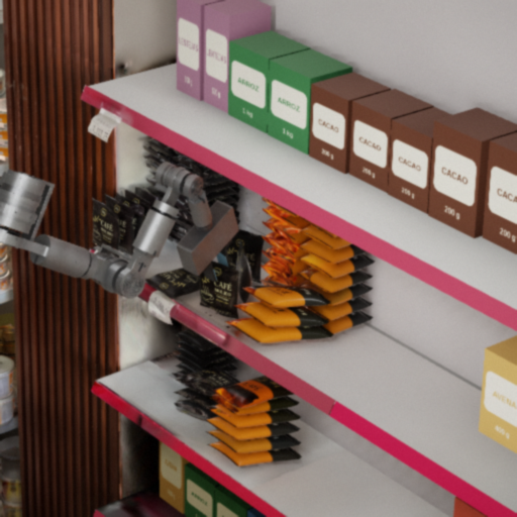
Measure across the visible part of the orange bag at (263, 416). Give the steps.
True size ≈ 19.4 cm
Edges: (215, 414), (297, 419)
Apparent size = √((297 - 215)² + (419 - 414)²) = 82 px
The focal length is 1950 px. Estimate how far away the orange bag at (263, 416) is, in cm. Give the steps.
Distance from the camera = focal length · true size / apparent size = 1950 · 19.4 / 82 = 461.3 cm
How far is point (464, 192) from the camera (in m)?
3.87
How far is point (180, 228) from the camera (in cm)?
474.8
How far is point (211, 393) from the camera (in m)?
4.74
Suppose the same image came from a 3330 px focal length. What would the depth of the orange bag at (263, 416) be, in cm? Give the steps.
Distance from the camera = focal length · true size / apparent size = 3330 · 19.4 / 82 = 787.8 cm
